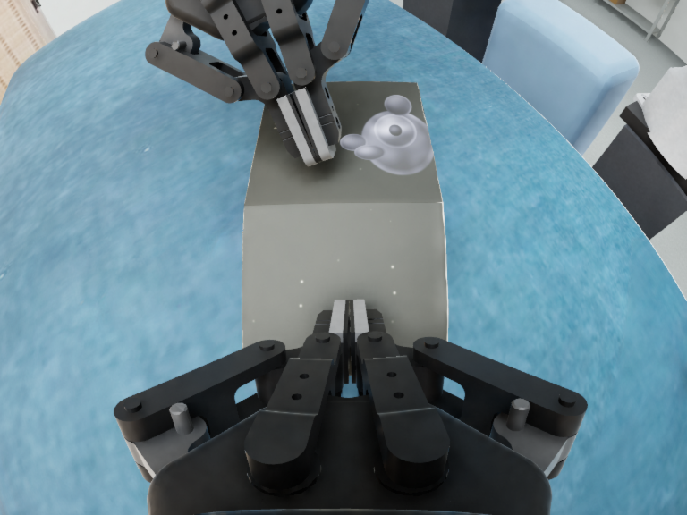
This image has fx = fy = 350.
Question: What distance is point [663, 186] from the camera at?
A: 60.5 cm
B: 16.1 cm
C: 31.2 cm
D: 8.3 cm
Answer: C

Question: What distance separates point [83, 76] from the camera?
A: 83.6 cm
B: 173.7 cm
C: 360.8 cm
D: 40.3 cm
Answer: D

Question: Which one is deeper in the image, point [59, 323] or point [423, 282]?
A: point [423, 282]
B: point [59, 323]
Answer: B

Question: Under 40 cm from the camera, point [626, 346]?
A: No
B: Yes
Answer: B

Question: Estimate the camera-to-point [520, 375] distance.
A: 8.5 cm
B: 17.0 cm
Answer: A

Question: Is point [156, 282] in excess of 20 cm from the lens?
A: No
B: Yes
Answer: B

